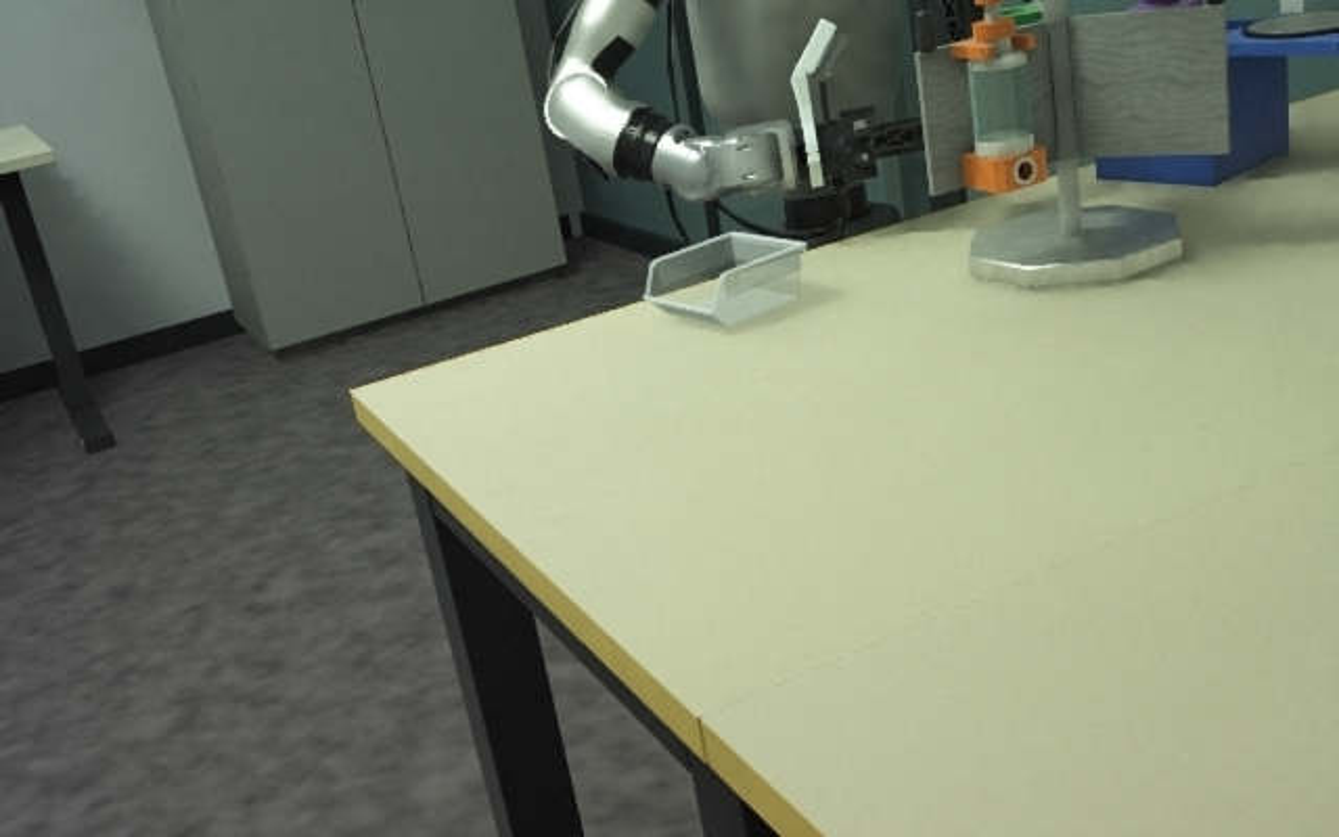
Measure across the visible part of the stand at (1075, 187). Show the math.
Real size ≈ 19.6 cm
Opposite edges: (1069, 14), (1079, 282)
Size in pixels = √((1079 - 1069)² + (282 - 14)²) = 268 px
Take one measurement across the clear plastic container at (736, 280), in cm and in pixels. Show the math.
Real size ≈ 12.2 cm
Opposite edges: (648, 268), (800, 289)
Size in pixels = √((800 - 648)² + (289 - 268)²) = 153 px
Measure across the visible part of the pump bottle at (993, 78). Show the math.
Real size ≈ 4.0 cm
Opposite edges: (968, 80), (1027, 76)
Size in pixels = √((1027 - 968)² + (80 - 76)²) = 59 px
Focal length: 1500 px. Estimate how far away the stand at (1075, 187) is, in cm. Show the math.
Distance from the camera = focal length · real size / size in pixels = 1500 · 19.6 / 268 = 109.7 cm
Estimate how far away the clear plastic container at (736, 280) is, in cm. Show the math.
Distance from the camera = focal length · real size / size in pixels = 1500 · 12.2 / 153 = 119.6 cm
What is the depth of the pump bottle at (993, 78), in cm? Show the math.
Distance from the camera = focal length · real size / size in pixels = 1500 · 4.0 / 59 = 101.7 cm
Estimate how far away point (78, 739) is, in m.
2.347
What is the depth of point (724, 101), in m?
1.491
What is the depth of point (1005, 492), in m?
0.801
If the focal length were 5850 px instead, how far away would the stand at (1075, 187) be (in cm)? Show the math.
Distance from the camera = focal length · real size / size in pixels = 5850 · 19.6 / 268 = 427.8 cm
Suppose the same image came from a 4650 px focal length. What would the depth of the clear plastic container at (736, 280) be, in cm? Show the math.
Distance from the camera = focal length · real size / size in pixels = 4650 · 12.2 / 153 = 370.8 cm
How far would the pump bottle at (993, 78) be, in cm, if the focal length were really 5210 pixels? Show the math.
Distance from the camera = focal length · real size / size in pixels = 5210 · 4.0 / 59 = 353.2 cm
